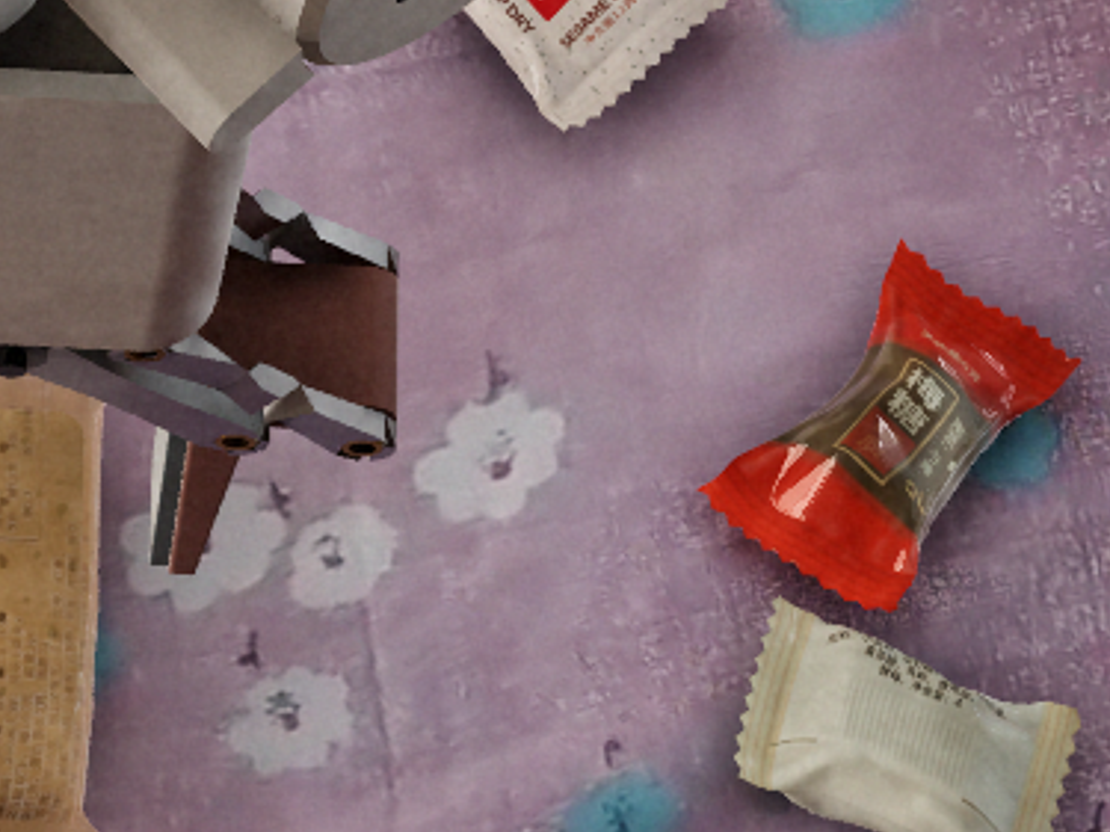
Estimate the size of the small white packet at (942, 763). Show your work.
Real size ≈ 5.5 cm
Opposite edges: (752, 691), (1059, 808)
Size in pixels = √((1059 - 752)² + (808 - 691)²) = 329 px
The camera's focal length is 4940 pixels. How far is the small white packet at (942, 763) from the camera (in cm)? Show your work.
Distance = focal length · real size / size in pixels = 4940 · 5.5 / 329 = 82.6 cm
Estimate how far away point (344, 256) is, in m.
0.718
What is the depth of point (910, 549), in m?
0.827
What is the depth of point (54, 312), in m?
0.659
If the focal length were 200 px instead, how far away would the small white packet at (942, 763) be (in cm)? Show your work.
Distance = focal length · real size / size in pixels = 200 · 5.5 / 329 = 3.3 cm
